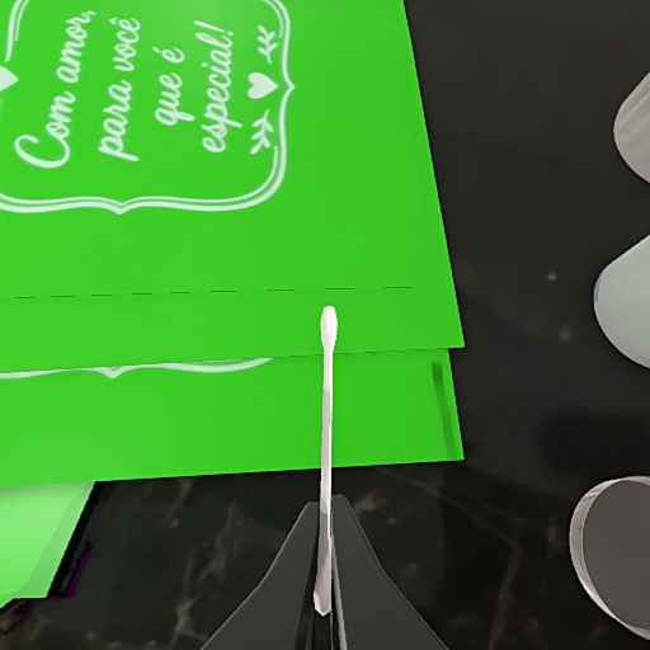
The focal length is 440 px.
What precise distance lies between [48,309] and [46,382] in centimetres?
4.0

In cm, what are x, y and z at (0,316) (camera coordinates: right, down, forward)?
(-17.3, -0.4, 23.4)

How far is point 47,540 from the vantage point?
208 mm

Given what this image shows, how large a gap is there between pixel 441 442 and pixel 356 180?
0.534ft

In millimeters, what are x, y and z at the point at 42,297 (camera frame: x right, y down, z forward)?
(-154, -15, 239)

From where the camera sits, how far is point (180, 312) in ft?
0.788

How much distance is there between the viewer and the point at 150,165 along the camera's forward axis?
0.267 m

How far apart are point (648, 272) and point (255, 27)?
0.955 feet

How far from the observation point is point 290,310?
9.64 inches

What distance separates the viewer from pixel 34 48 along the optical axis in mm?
291

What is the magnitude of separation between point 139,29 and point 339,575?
359 mm

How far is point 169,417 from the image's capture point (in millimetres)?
224

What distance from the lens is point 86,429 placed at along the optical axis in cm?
22.0

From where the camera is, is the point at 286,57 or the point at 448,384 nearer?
the point at 448,384

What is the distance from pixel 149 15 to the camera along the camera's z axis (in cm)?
30.6

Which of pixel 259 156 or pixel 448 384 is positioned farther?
pixel 259 156

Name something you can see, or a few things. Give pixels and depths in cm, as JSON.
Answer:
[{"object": "white cotton swab", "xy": [323, 593], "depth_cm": 9.2}]

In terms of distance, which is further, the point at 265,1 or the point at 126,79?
the point at 265,1
